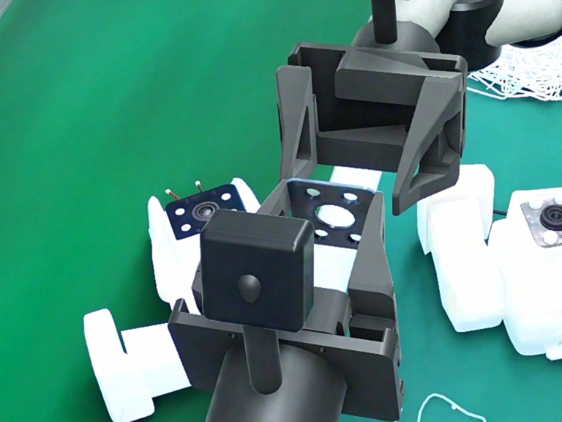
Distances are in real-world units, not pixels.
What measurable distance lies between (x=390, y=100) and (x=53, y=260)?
1.450ft

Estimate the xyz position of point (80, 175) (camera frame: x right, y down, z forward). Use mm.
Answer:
(-179, -32, 1134)

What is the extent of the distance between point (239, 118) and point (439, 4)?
0.43 m

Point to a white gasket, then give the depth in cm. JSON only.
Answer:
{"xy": [443, 397], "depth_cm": 91.6}

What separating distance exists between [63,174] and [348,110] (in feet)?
1.49

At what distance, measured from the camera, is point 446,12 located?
2.533 feet

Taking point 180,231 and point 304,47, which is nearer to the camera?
point 304,47

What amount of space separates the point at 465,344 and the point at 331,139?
280 mm

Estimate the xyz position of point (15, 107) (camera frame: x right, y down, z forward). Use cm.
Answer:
(-25.5, -9.9, 121.5)

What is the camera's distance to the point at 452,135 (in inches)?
27.85

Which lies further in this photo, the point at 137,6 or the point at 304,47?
the point at 137,6

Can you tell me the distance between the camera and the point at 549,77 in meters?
1.15

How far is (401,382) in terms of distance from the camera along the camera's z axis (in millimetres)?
578

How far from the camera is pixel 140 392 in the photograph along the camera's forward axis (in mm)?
907

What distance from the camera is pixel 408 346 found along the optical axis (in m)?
0.96

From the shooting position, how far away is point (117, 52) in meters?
1.26

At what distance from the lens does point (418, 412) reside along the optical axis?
35.92 inches

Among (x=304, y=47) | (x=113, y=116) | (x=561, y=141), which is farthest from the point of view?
(x=113, y=116)
